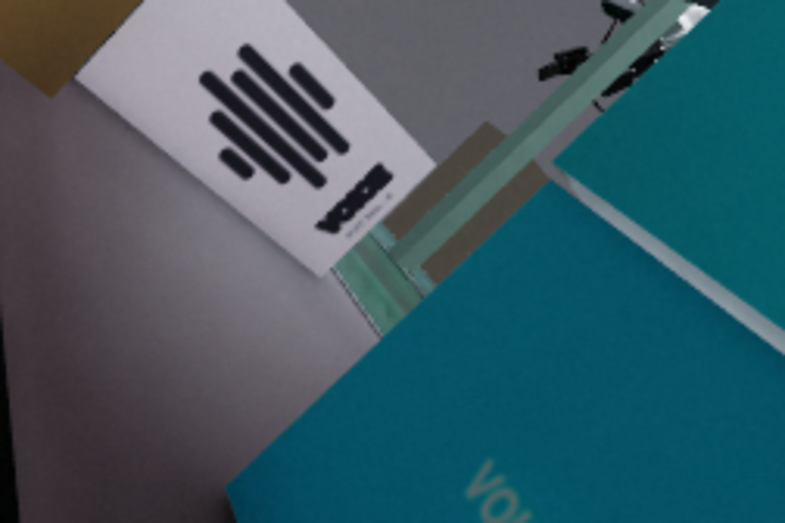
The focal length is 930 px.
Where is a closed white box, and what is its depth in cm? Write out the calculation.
Position in the image: (275, 160)
Endpoints: (195, 173), (324, 44)
Apparent span = √((324 − 195)² + (173 − 44)²) = 182 px
Real span ≈ 10.8 cm
Depth = focal length × real span / apparent span = 930 × 10.8 / 182 = 55.2 cm
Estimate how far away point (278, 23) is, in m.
0.527
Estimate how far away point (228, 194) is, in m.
0.576
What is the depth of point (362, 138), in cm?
58.9
